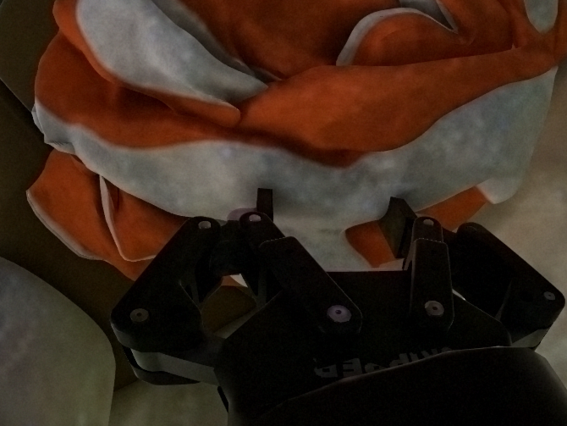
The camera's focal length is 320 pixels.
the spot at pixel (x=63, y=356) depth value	31 cm.
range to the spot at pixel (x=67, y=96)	17 cm.
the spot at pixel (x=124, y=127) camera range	15 cm.
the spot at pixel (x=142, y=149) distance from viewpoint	16 cm.
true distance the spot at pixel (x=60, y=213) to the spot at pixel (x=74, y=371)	22 cm.
